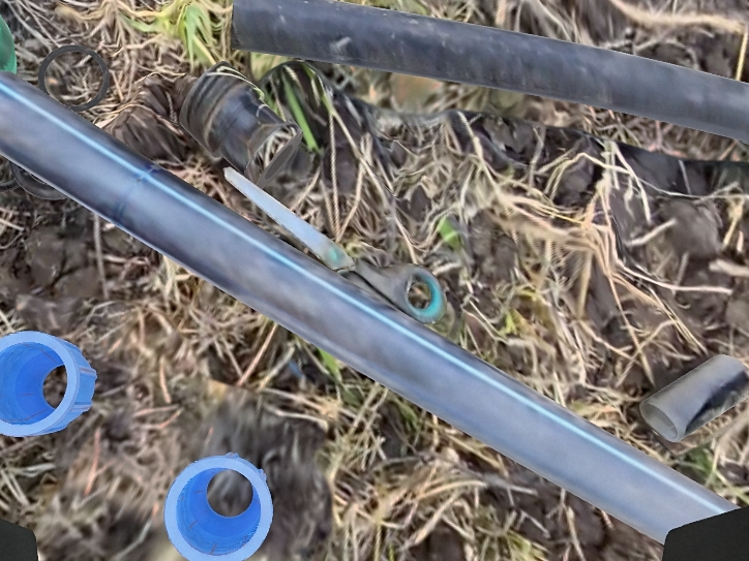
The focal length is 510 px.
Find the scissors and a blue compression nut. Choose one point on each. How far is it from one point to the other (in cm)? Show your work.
Scissors: pixel (388, 286), depth ≈ 32.6 cm
Blue compression nut: pixel (12, 380), depth ≈ 28.8 cm
Difference across the image ≈ 22.5 cm
Depth difference = 32.6 − 28.8 = 3.8 cm
Total distance = √(difference across the image² + depth difference²) = √(22.5² + 3.8²) = 22.8 cm
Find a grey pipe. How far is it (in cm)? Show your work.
Pixel: (111, 164)
Opposite edges: (323, 350), (360, 287)
Apparent span = √((360 − 323)² + (350 − 287)²) = 73 px
True span ≈ 2.7 cm
Depth = focal length × true span / apparent span = 510 × 2.7 / 73 = 18.9 cm
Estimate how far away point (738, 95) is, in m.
0.327
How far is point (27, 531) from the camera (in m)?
0.068
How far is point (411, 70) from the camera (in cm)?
31.8
